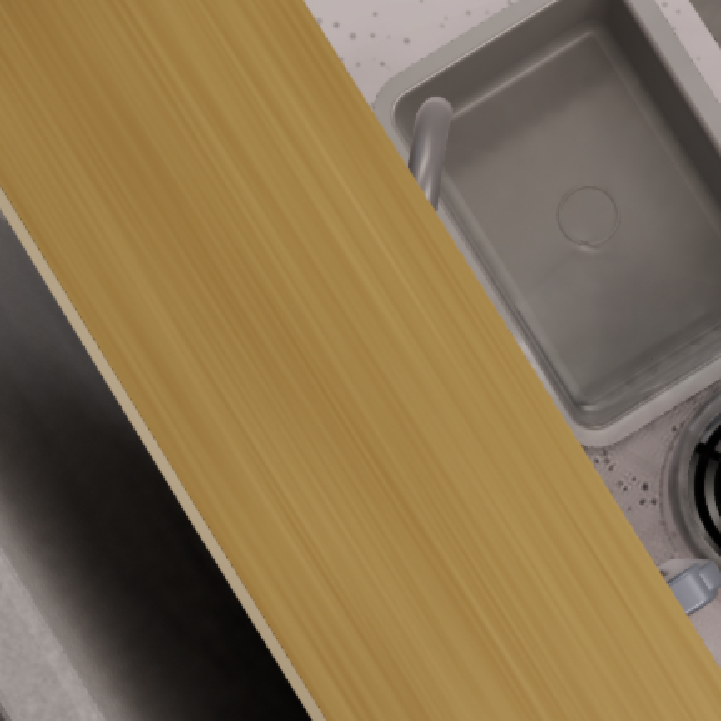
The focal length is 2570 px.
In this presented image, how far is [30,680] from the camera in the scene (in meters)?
1.13

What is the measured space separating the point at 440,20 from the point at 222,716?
1.449ft

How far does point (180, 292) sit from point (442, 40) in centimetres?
50.4

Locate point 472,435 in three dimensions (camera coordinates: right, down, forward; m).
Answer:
(0.048, 0.032, 1.104)

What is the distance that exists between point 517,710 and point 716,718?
0.09 meters

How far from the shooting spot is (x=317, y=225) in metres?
1.11

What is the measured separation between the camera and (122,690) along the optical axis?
1.23 metres

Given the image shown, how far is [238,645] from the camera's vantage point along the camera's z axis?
1851 millimetres

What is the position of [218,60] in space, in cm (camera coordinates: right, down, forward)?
(-6.2, -13.0, 111.9)

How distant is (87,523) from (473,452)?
41.3 cm

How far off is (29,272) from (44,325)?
0.452 ft

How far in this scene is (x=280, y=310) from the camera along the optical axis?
1.11m

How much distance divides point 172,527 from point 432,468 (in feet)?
2.67

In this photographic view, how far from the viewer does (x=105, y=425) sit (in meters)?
1.87

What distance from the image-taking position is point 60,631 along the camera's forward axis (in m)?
1.16

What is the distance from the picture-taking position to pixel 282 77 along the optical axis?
1118 mm

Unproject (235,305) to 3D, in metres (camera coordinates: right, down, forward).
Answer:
(-0.054, -0.024, 1.112)

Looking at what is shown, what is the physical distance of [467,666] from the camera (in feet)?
3.60
